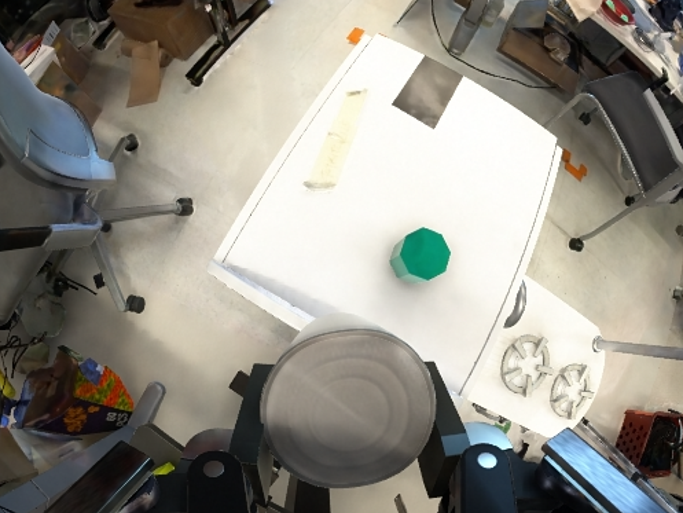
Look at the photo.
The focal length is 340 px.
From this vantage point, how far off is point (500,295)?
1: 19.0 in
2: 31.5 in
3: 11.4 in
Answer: 3
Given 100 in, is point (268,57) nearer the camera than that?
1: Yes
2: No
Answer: 1
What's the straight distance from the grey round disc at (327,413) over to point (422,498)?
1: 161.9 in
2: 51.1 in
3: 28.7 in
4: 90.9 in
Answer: 2
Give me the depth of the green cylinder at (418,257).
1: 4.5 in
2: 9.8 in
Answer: 2
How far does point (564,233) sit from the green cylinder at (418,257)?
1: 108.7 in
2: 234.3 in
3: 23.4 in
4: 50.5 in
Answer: 4
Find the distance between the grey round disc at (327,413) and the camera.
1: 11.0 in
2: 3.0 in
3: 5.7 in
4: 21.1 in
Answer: 2
